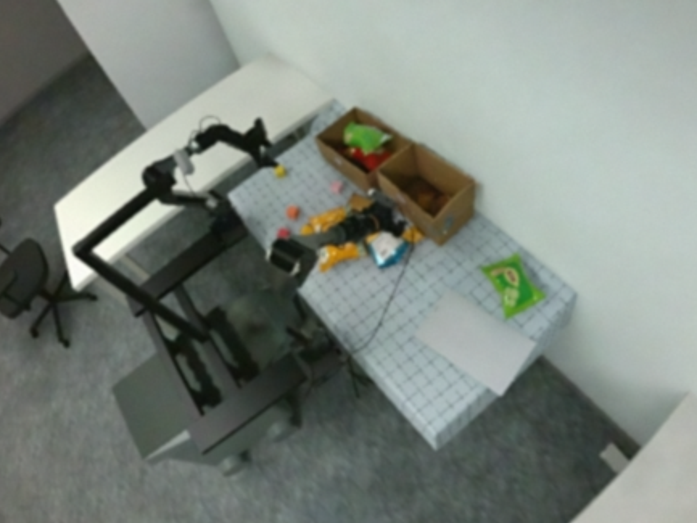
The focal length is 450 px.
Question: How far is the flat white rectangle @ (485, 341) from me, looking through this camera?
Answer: 4.3 feet

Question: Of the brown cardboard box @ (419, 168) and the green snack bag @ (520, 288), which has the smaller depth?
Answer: the green snack bag

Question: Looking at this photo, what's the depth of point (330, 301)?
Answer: 4.9 feet

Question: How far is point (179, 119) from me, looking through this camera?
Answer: 6.7 feet

